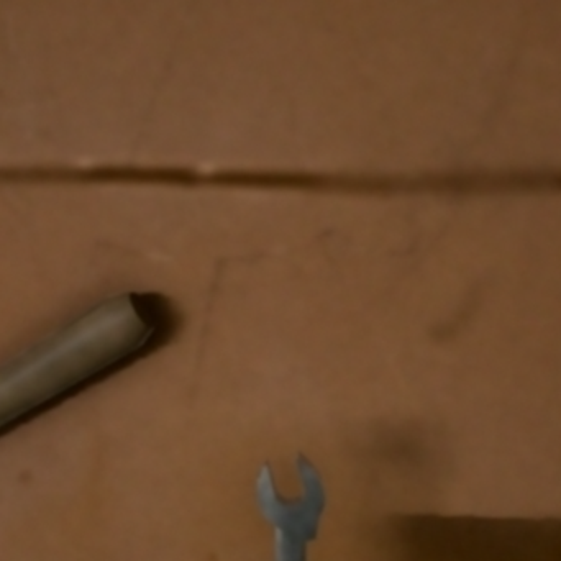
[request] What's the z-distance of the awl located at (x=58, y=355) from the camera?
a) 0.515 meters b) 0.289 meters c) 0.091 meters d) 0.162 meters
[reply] d
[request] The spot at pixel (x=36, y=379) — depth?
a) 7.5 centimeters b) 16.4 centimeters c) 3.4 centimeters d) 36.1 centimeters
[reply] b
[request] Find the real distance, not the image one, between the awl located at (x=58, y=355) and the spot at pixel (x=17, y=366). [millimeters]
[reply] 13 millimeters
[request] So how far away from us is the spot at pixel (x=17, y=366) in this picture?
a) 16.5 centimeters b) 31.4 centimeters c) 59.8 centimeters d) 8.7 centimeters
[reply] a
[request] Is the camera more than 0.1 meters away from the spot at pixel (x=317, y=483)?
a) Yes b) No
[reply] a
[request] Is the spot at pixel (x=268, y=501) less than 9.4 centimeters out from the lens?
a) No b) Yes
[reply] a
